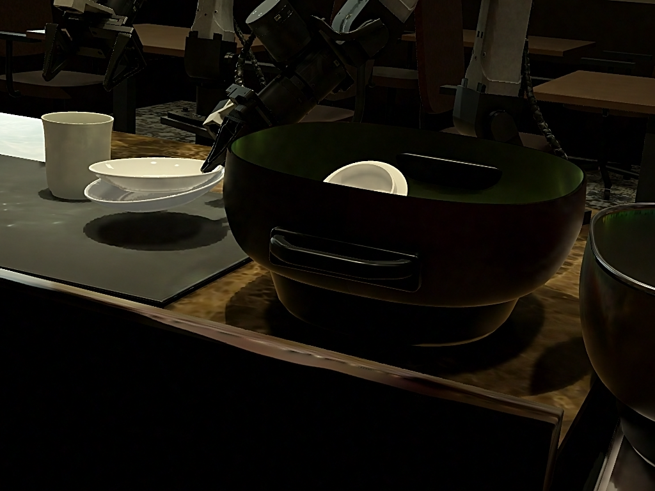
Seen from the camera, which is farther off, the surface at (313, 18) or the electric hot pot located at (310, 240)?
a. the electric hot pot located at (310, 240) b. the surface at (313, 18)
b
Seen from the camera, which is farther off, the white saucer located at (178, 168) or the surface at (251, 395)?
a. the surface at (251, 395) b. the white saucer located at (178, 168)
b
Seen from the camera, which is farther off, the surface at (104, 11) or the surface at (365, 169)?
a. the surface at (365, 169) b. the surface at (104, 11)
b
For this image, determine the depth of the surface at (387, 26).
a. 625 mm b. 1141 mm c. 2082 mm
b
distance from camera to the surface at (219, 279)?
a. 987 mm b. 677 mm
a
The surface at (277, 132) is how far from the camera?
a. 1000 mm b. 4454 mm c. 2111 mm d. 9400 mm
a
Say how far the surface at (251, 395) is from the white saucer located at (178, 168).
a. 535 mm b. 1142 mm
a
